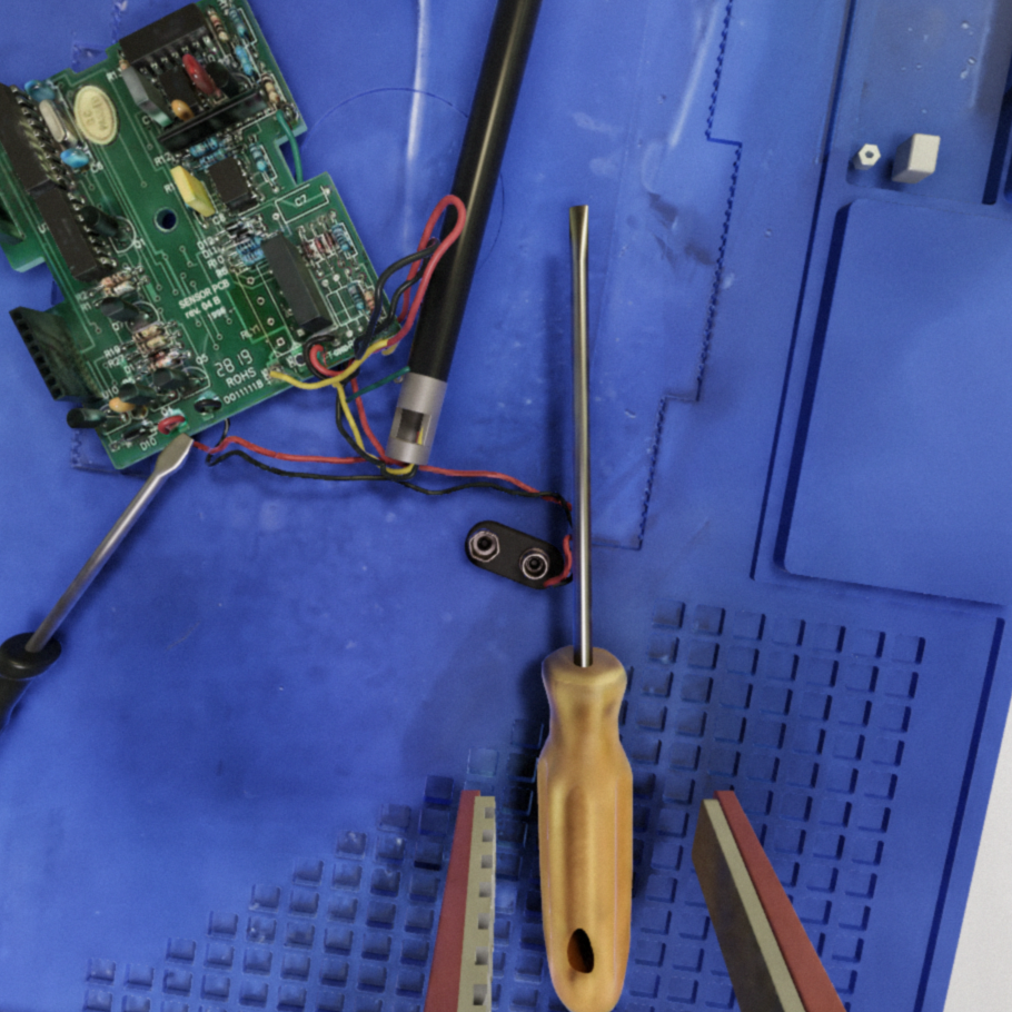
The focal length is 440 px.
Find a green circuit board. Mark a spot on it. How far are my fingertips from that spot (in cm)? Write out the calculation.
Where the fingertips would meet: at (594, 824), depth: about 9.2 cm
Green circuit board: at (136, 286), depth: about 10.0 cm
Forward = object depth - fingertip depth = 10.0 - 9.2 = 0.8 cm
Right of the fingertips: about -10.3 cm
Down from the fingertips: about -11.6 cm
Total distance = sqrt(forward^2 + right^2 + down^2) = sqrt(0.8^2 + (-10.3)^2 + (-11.6)^2) = 15.5 cm
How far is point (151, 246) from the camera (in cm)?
10.0
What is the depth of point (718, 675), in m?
0.109
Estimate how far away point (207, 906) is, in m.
0.113
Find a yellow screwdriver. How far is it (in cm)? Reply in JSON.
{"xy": [587, 931], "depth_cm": 9.2}
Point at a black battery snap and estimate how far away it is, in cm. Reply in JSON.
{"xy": [500, 557], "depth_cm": 10.5}
